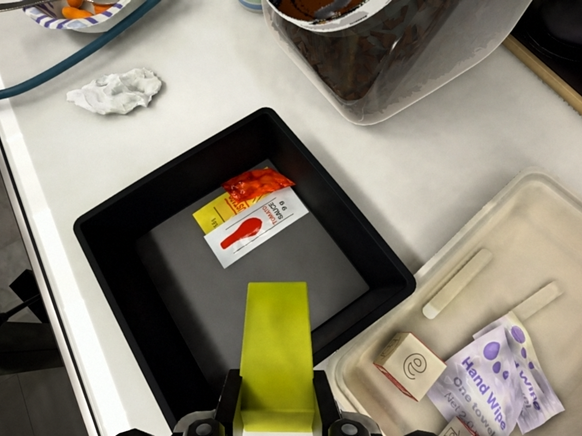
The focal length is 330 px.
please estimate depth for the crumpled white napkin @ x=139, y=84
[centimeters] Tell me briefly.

Maybe 32.0 cm.

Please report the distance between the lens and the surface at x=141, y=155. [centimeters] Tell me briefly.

The surface at x=141, y=155 sits about 30.5 cm away.

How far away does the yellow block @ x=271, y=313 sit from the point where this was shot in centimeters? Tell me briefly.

Estimated at 15.3 cm.

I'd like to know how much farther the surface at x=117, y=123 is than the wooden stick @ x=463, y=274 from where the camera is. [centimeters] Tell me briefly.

Just about 5.5 cm.

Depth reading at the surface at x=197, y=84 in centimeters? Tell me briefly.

33.0 cm from the camera.

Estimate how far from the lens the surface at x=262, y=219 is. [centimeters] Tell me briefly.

27.5 cm.

